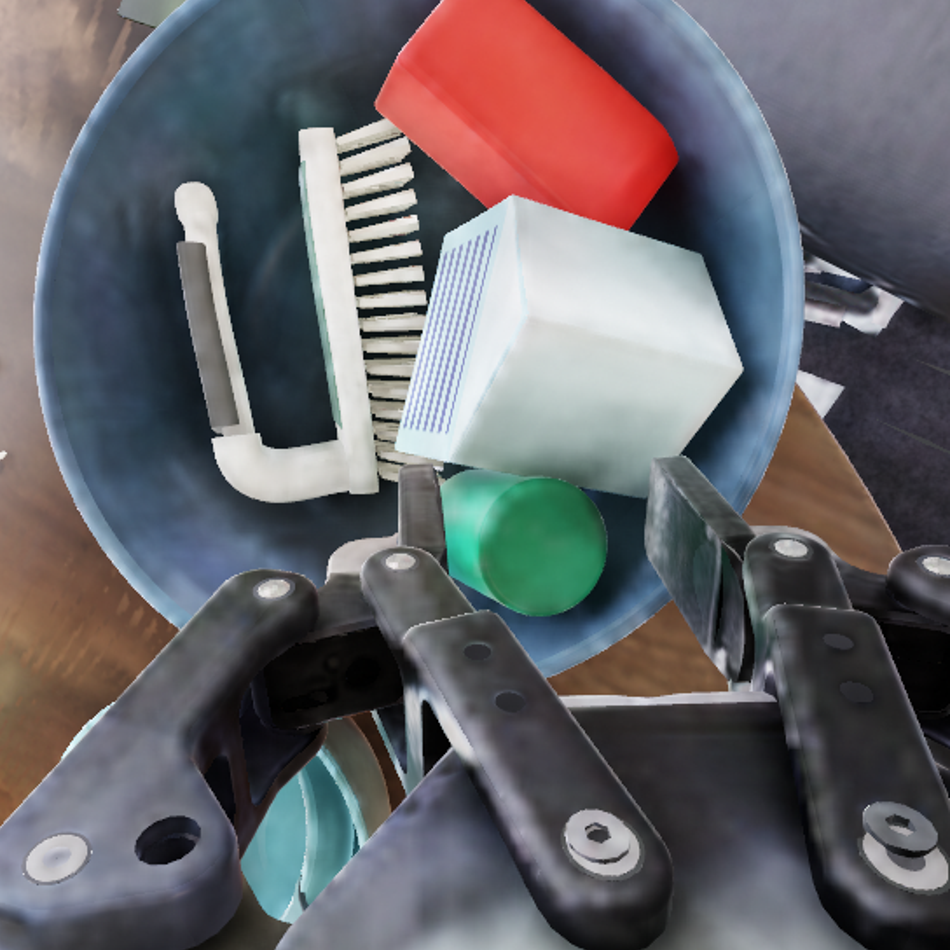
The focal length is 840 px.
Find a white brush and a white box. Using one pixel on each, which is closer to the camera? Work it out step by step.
White brush: at (344, 364), depth: about 22.4 cm
White box: at (636, 332), depth: about 16.4 cm
Compare the depths: 16.4 < 22.4
Closer to the camera: white box
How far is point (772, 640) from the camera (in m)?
0.099
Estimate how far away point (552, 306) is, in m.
0.158
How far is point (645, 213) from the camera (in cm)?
21.3
